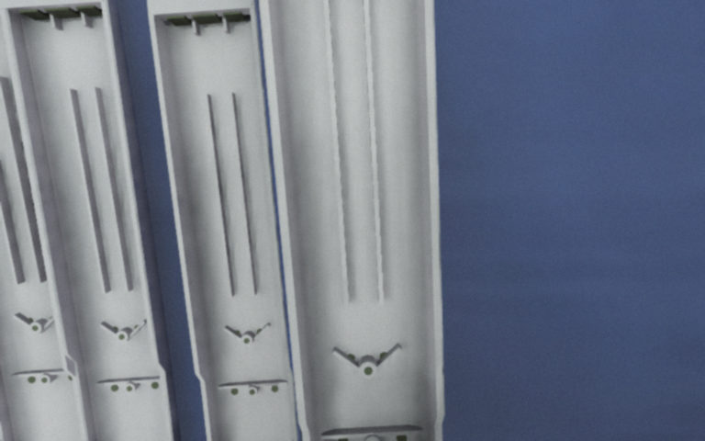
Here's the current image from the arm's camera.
camera depth of pixel column 566, row 404	125 mm
camera range to the long narrow strip located at column 59, row 54	107 mm
pixel column 330, row 110 depth estimate	72 mm
